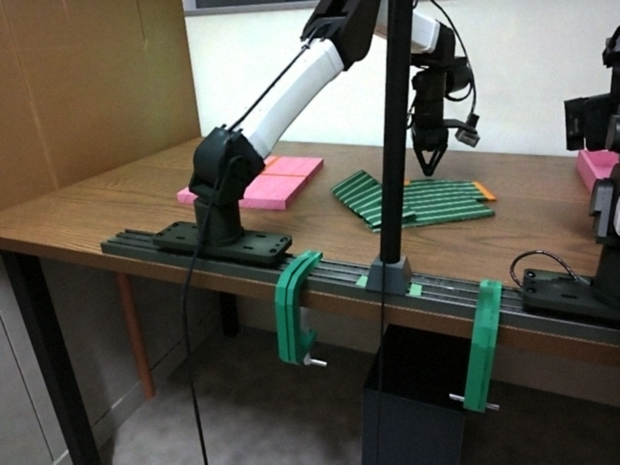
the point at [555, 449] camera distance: 123 centimetres.
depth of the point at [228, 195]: 60 centimetres.
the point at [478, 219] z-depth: 80 centimetres.
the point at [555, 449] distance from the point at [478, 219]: 83 centimetres.
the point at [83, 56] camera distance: 107 centimetres.
